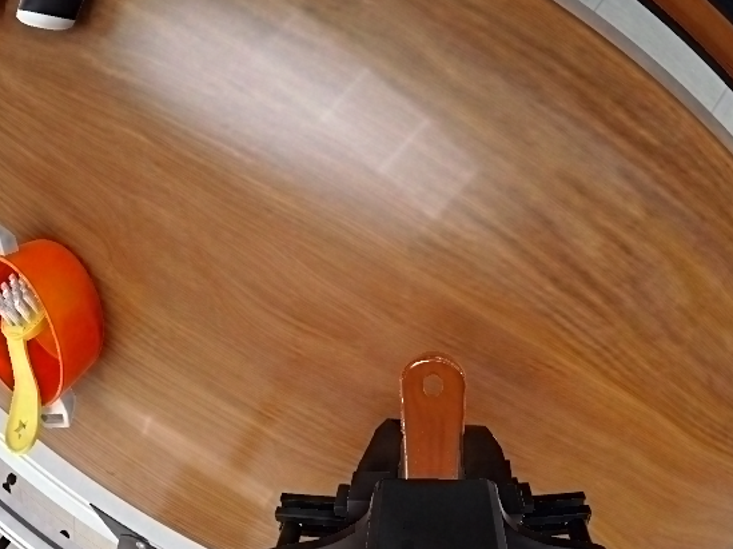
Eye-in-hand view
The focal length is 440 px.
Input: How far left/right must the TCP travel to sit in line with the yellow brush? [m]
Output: left: 0.209
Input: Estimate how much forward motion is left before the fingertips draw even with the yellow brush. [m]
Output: 0.007
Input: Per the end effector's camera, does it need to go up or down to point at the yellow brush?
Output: up
